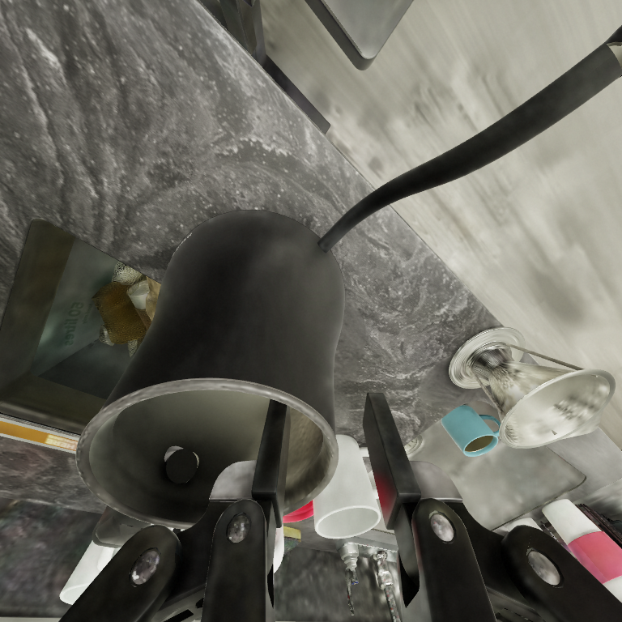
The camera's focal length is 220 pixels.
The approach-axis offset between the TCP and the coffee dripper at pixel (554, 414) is 3.7 in.
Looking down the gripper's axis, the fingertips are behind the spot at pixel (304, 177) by 5.3 in.
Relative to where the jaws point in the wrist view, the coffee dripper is 4.9 in down.
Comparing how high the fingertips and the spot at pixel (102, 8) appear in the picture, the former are lower.
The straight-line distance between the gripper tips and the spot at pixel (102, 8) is 10.0 in.
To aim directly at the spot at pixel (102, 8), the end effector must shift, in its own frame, up.
